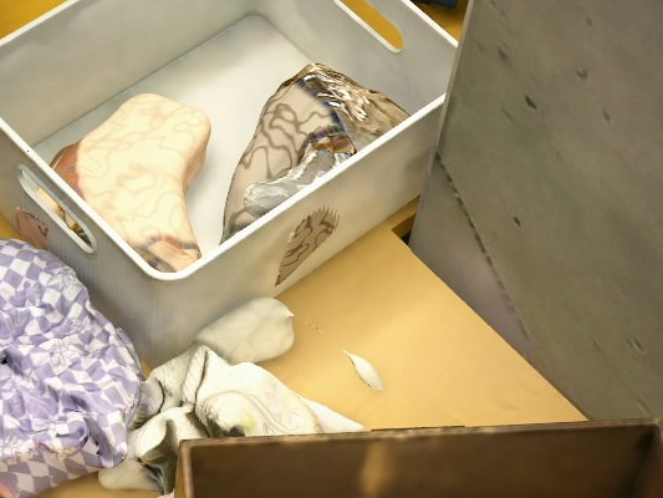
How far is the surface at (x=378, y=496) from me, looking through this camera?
It's roughly 1.48 m from the lens.
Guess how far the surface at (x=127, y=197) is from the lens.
Around 1.76 m.
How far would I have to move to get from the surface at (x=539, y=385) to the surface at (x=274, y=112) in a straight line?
Roughly 0.35 m in a straight line.
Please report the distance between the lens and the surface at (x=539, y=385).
Estimated at 1.78 m.
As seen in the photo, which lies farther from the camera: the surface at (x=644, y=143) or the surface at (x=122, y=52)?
The surface at (x=122, y=52) is further away.
